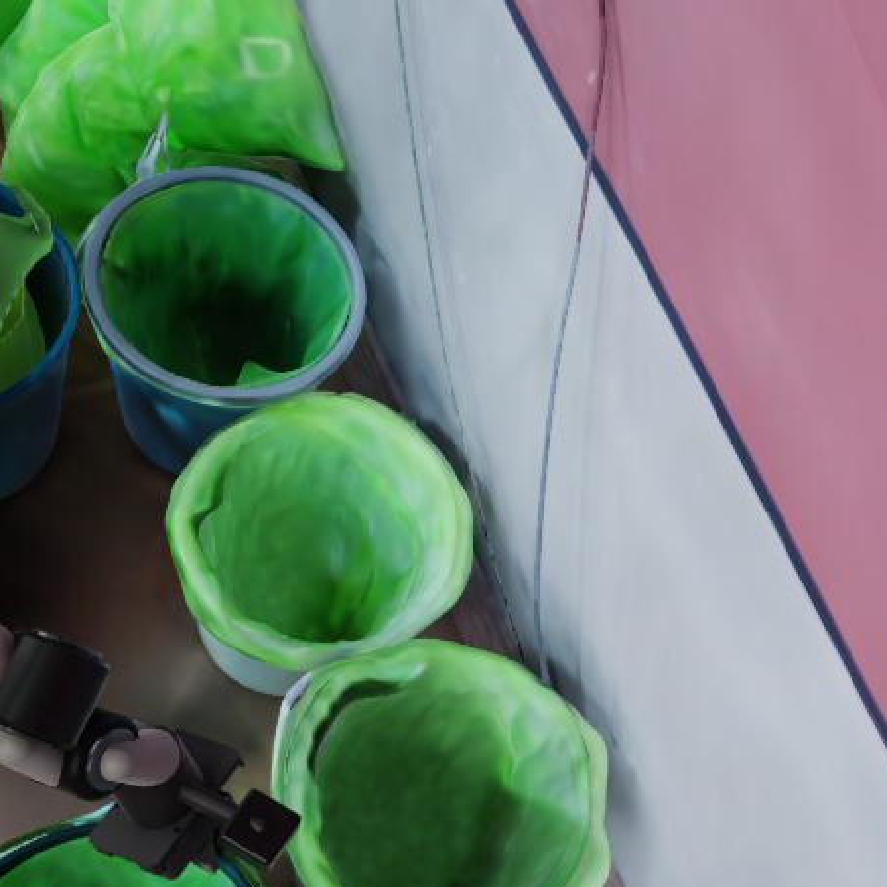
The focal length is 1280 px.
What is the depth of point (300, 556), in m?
1.428
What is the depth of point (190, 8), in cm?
130.8
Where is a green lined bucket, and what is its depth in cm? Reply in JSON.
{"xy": [336, 560], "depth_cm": 143.4}
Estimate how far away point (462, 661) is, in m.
1.170
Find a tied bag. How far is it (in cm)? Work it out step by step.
Position in the image: (217, 54)
Opposite edges: (140, 89), (324, 80)
Span in the image = √((324 − 140)² + (89 − 80)²) = 184 px
True span ≈ 18.8 cm
Depth = focal length × true span ÷ span in the image = 1280 × 18.8 ÷ 184 = 130.8 cm
